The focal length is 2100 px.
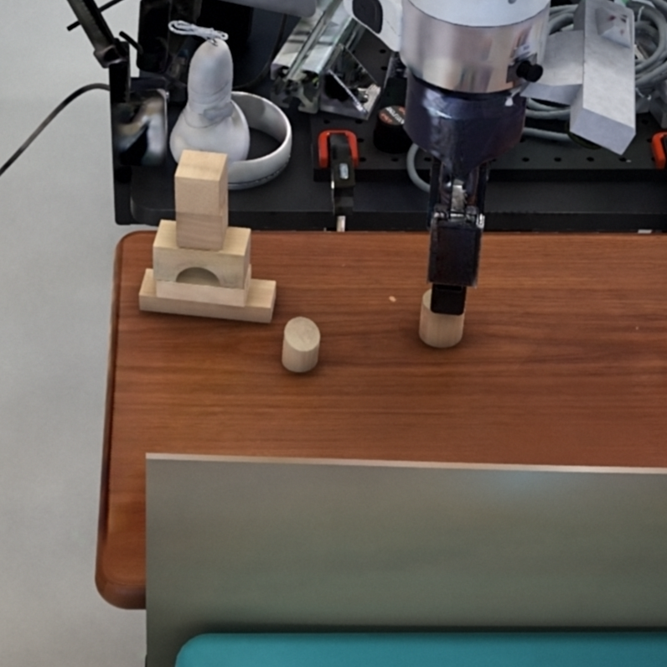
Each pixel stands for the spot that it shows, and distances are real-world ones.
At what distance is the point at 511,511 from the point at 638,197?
0.553 meters

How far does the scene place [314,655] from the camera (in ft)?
3.935

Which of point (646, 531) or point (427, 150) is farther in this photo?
point (427, 150)

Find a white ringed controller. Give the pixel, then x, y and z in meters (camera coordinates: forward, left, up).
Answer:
(206, 110), at (1.575, 0.095, 0.168)

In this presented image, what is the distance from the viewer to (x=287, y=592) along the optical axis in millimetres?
1193

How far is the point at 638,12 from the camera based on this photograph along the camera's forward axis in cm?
168.2

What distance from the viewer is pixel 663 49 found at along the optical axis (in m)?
1.646

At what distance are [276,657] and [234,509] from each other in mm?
119

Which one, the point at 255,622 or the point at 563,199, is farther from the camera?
the point at 563,199

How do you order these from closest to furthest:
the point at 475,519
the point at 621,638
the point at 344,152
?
the point at 475,519 < the point at 621,638 < the point at 344,152

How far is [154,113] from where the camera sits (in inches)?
62.79

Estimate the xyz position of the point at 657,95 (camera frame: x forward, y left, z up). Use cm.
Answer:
(164.4, -25.3, 18.6)

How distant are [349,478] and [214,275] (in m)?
0.341

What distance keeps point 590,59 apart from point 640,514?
0.292m

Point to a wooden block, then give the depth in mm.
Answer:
(211, 187), 1346 mm

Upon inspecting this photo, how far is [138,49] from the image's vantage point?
1.581 meters

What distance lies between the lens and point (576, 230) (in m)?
2.700

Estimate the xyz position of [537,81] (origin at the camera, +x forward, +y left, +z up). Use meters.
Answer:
(1.246, -0.121, 0.149)

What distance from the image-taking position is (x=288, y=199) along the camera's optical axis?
1604 millimetres

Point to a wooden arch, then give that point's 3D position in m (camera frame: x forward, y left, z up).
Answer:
[235, 270], at (1.387, 0.065, 0.042)
